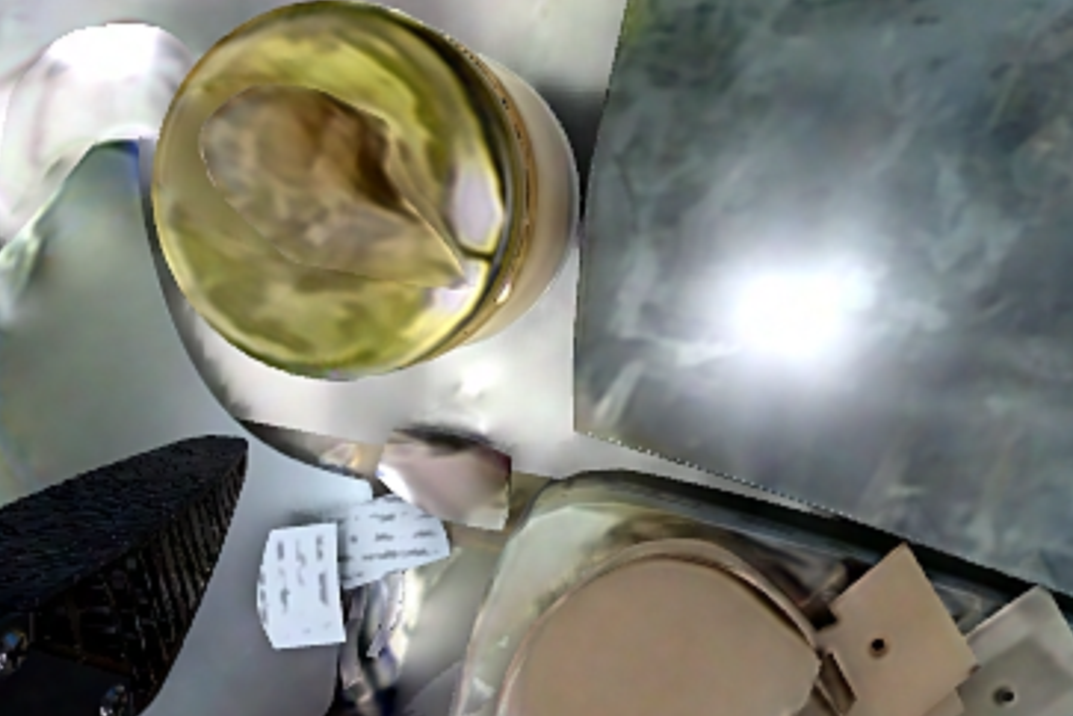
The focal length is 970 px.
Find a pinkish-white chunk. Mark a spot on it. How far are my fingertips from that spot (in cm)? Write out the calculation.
Where the fingertips would meet: pixel (277, 190), depth ≈ 19.9 cm
Pinkish-white chunk: pixel (418, 465), depth ≈ 28.9 cm
Ahead = object depth − fingertip depth = 28.9 − 19.9 = 9.0 cm
Right of the fingertips ≈ 0.9 cm
Down from the fingertips ≈ 7.5 cm
Distance = √(ahead² + right² + down²) = √(9.0² + 0.9² + 7.5²) = 11.7 cm
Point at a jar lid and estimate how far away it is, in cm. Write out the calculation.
Position in the image: (347, 119)
Edges: (254, 18), (425, 360)
Size in pixels = √((425 − 254)² + (360 − 18)²) = 382 px
Actual size ≈ 8.3 cm
Depth = focal length × actual size ÷ size in pixels = 970 × 8.3 ÷ 382 = 21.1 cm
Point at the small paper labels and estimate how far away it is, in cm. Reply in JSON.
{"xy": [300, 569], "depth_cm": 28.8}
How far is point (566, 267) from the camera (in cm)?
28.9
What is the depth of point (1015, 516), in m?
0.246
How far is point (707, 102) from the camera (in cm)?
25.2
